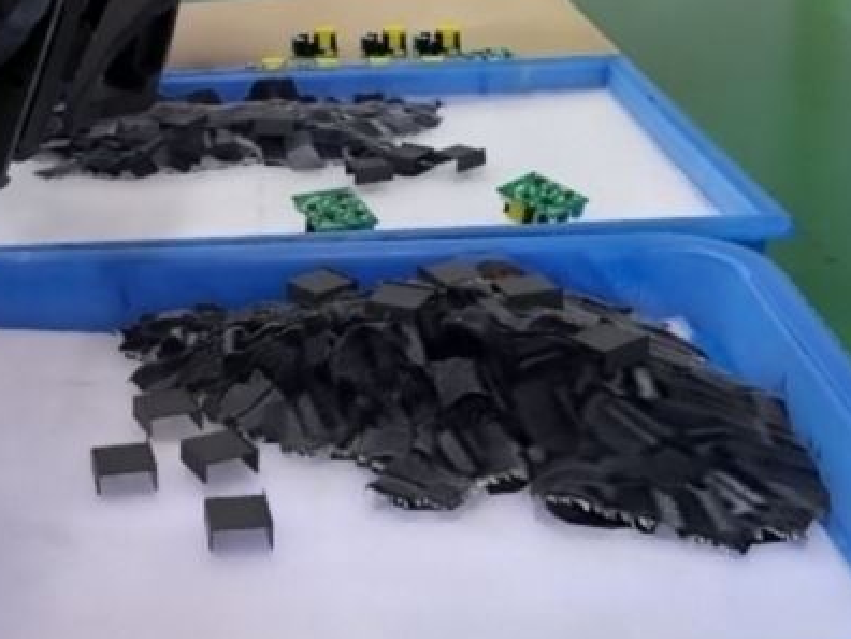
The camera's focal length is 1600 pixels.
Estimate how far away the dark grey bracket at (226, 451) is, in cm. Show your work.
Actual size ≈ 2.7 cm
Endpoints: (183, 461), (255, 445)
Size in the image = sqrt((255 - 183)^2 + (461 - 445)^2) = 74 px
Distance = focal length * actual size / size in the image = 1600 * 2.7 / 74 = 58.4 cm
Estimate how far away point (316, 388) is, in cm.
60.6
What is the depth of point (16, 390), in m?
0.636
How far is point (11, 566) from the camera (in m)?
0.511
